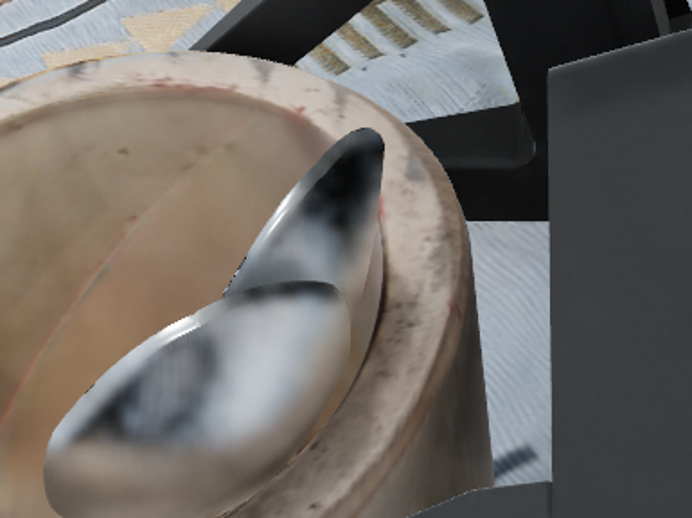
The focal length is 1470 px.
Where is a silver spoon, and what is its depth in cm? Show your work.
Position in the image: (212, 425)
Opposite edges: (62, 515), (348, 311)
Span in pixels = √((348 - 62)² + (515 - 311)²) = 351 px
Real span ≈ 3.4 cm
Distance from the camera = focal length · real span / span in pixels = 1470 · 3.4 / 351 = 14.2 cm
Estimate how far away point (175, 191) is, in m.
0.205
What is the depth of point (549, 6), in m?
0.191
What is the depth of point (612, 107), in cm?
12.5
